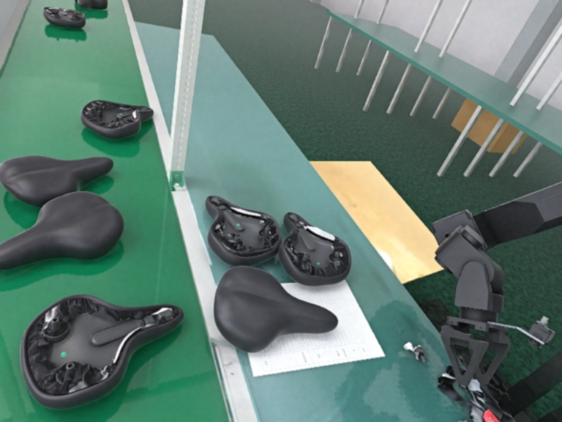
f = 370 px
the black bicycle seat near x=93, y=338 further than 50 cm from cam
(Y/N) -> Y
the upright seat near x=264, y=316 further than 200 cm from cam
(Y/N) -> N
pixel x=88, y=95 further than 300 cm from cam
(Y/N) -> N
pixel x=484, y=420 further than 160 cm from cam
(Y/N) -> N
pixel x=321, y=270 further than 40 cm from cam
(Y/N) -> Y
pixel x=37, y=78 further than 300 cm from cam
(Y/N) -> N
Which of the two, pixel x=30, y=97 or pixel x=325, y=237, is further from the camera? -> pixel x=30, y=97
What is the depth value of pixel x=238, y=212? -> 97.3 cm
